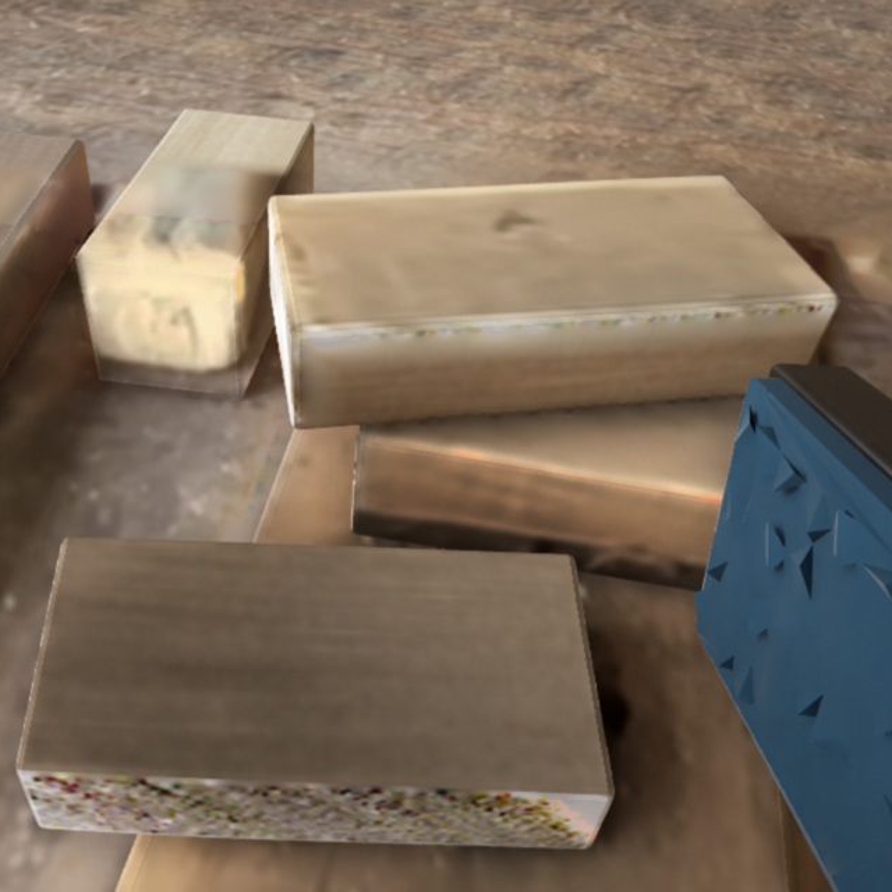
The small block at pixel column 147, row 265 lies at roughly 13.1 centimeters from the camera.
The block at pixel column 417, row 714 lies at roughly 8.2 centimeters from the camera.
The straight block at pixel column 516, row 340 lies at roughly 9.4 centimeters from the camera.
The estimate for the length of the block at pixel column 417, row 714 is 4.6 centimeters.
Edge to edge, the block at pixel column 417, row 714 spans 2.5 centimeters.
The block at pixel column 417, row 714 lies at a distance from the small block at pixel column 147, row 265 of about 7.4 centimeters.
